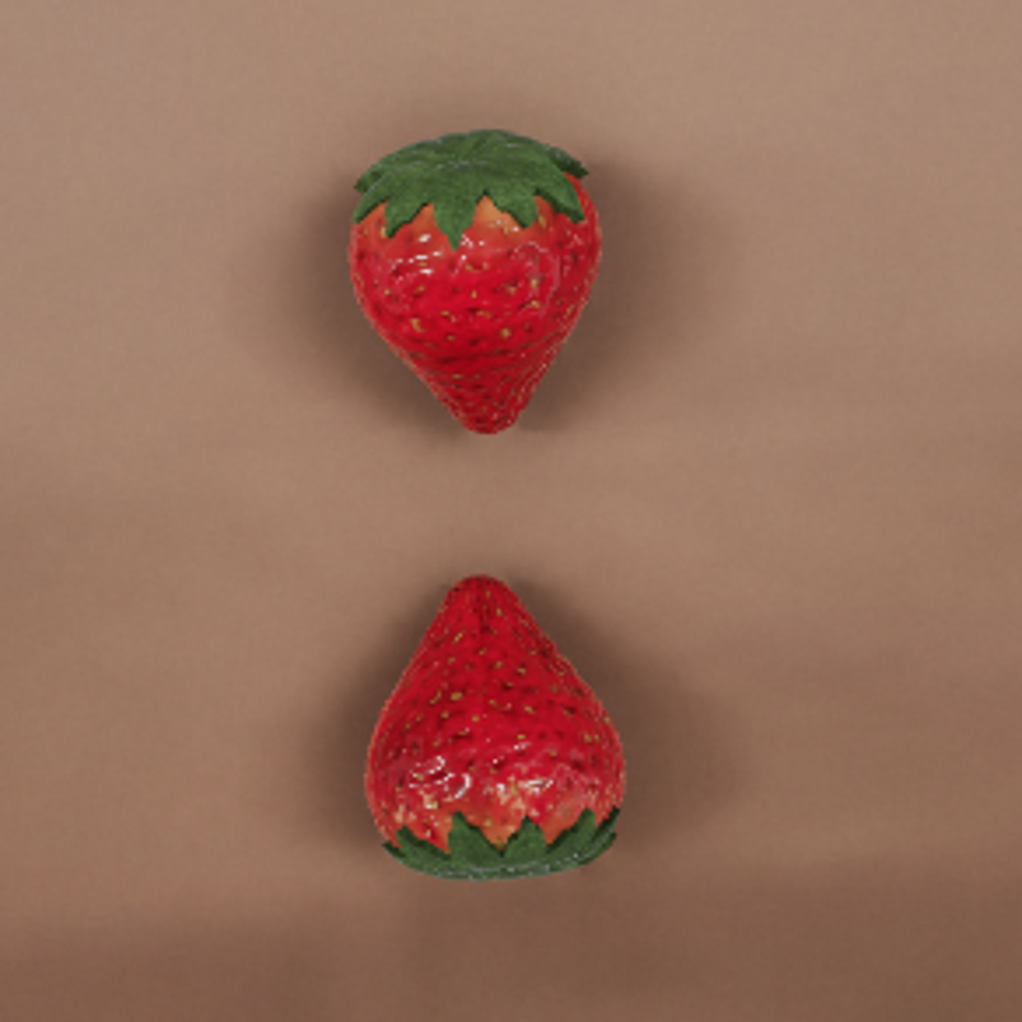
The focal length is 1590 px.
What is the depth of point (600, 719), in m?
0.206
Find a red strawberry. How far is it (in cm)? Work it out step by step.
Position in the image: (498, 750)
Edges: (393, 689), (618, 817)
Apparent size = sqrt((618 - 393)^2 + (817 - 689)^2) = 259 px
True size: about 3.3 cm
Distance from the camera = focal length * true size / apparent size = 1590 * 3.3 / 259 = 20.3 cm
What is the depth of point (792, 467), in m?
0.220
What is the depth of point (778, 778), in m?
0.225
